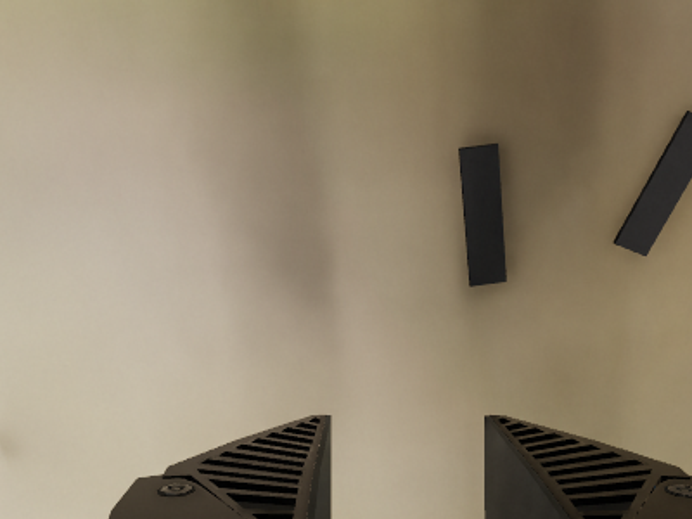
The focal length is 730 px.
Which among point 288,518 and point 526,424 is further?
point 526,424

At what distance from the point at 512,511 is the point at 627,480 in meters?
0.024

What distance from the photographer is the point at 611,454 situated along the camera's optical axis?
130mm

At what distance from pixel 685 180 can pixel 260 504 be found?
13.9cm

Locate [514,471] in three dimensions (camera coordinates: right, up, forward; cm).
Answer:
(3.0, -3.8, 13.0)

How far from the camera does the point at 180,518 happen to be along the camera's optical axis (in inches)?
3.95

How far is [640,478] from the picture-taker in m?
0.116

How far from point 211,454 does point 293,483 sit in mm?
22

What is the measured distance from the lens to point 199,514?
0.333ft

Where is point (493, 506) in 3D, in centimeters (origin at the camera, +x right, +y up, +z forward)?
(3.0, -5.0, 14.8)

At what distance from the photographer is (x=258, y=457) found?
0.129 metres

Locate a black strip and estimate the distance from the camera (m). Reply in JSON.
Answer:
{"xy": [488, 198], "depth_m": 0.186}

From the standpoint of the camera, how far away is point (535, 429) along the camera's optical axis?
147mm

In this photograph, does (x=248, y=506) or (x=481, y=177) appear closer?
(x=248, y=506)

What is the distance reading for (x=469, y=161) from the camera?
0.599 ft

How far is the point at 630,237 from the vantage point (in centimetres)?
19.1

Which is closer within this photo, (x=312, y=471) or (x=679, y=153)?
(x=312, y=471)

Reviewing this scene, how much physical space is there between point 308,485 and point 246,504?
0.034 feet
